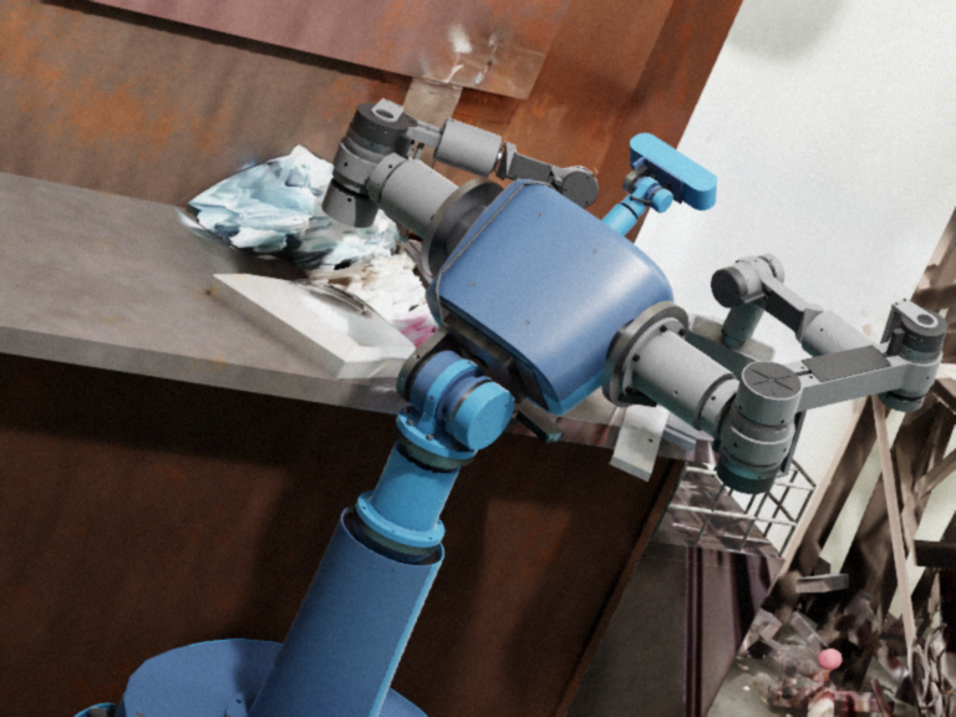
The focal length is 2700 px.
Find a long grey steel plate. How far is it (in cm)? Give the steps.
Location: (642, 430)
Edges: (618, 432), (658, 444)
Span in the image = sqrt((658 - 618)**2 + (444 - 432)**2) = 42 px
True span ~ 7.0 cm
Distance from the camera = focal length * true span / span in the image = 2700 * 7.0 / 42 = 450.0 cm
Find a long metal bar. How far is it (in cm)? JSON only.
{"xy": [538, 425], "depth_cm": 418.6}
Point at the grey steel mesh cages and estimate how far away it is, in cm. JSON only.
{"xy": [754, 518], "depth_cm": 478.6}
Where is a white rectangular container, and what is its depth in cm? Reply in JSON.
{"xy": [337, 339], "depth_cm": 408.3}
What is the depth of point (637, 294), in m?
3.789
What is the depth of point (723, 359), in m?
4.088
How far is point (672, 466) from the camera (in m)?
4.530
